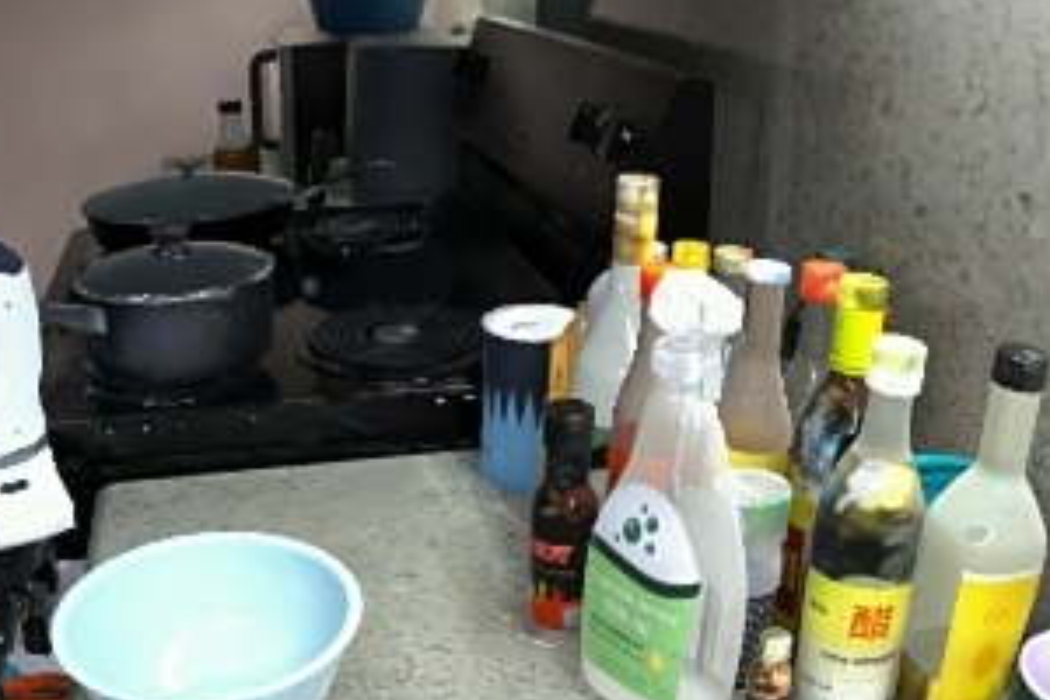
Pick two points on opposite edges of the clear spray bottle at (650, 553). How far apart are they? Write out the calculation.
Actual size ≈ 9.6 cm
Endpoints: (588, 547), (745, 563)
Apparent size = √((745 − 588)² + (563 − 547)²) = 158 px
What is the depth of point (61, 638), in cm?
61.9
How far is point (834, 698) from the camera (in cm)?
65.3
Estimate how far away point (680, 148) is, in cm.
95.9
